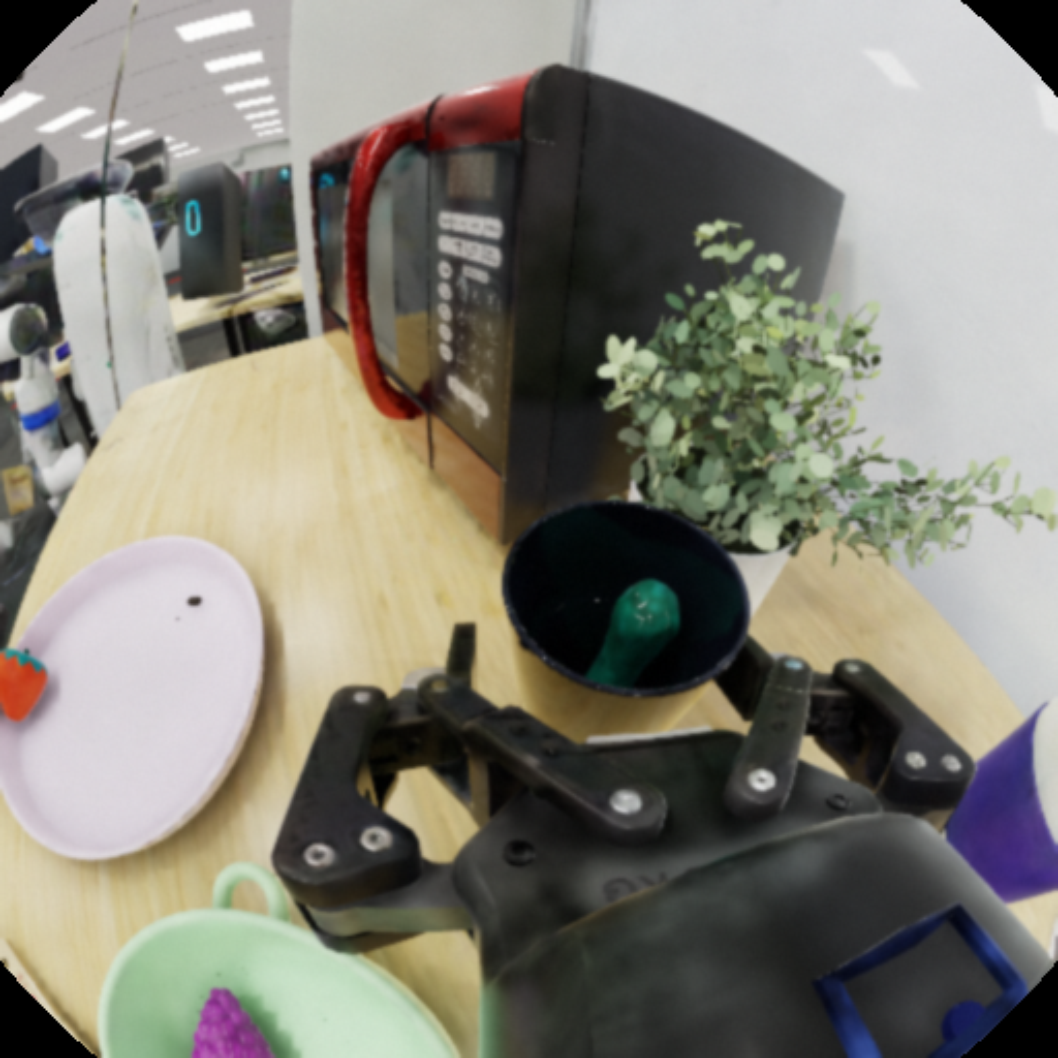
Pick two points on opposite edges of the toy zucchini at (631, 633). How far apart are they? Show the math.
Actual span ≈ 2.2 cm
Edges: (609, 624), (663, 647)
Span in the image = √((663 − 609)² + (647 − 624)²) = 59 px
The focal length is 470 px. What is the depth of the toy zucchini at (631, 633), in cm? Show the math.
Distance from the camera = focal length × actual span ÷ span in the image = 470 × 2.2 ÷ 59 = 17.5 cm
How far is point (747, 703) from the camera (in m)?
0.13
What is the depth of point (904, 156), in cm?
22.3
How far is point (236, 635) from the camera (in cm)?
25.8
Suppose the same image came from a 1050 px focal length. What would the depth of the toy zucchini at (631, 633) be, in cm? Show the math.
Distance from the camera = focal length × actual span ÷ span in the image = 1050 × 2.2 ÷ 59 = 39.2 cm
